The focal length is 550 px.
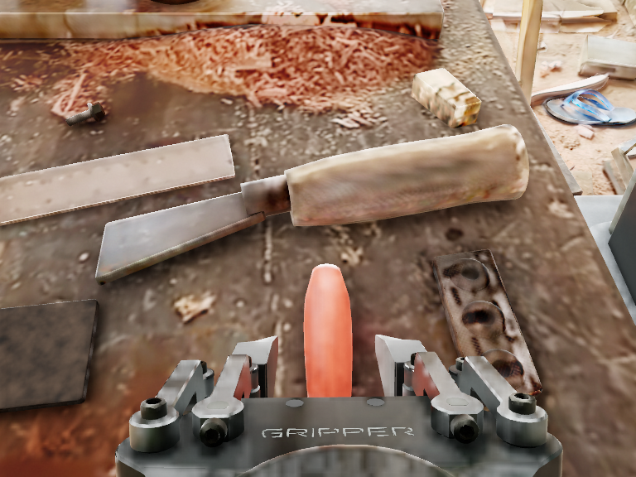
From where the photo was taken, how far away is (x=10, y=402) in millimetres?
235

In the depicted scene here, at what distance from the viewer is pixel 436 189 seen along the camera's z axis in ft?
0.926

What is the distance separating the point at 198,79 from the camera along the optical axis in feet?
1.277

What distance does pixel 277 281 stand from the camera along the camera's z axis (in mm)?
280

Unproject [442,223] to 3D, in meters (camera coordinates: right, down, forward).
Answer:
(0.069, -0.008, 0.304)

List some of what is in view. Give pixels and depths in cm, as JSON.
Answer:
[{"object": "ruler", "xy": [136, 179], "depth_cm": 32.3}, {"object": "blue flip flop", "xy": [593, 114], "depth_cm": 170.6}, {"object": "wood handled chisel", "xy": [383, 190], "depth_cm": 27.8}]

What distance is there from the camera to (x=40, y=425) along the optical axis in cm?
23.4

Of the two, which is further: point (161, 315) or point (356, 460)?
point (161, 315)

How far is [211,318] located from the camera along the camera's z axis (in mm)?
266

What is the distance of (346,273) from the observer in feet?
0.929

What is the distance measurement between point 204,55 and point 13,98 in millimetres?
133

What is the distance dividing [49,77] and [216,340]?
25.5 cm

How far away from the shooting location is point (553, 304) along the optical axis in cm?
27.1

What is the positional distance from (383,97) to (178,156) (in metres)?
0.144

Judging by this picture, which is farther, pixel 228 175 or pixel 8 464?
pixel 228 175

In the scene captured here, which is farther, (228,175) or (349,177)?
(228,175)

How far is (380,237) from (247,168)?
0.094 meters

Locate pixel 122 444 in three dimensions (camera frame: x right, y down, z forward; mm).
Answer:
(-41, 43, 116)
